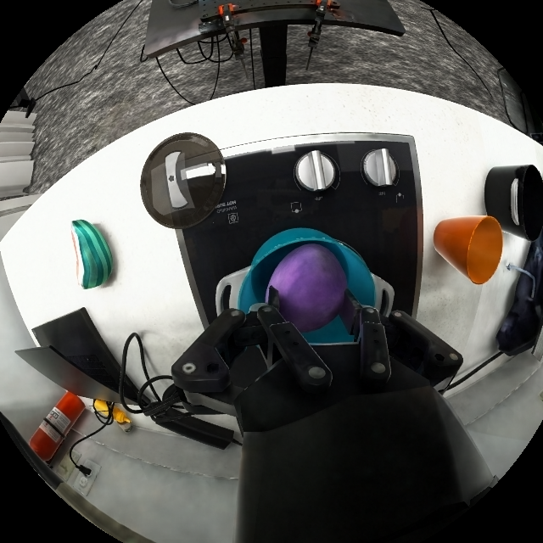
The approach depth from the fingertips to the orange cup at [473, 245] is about 40 mm.
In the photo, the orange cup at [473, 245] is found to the right of the gripper.
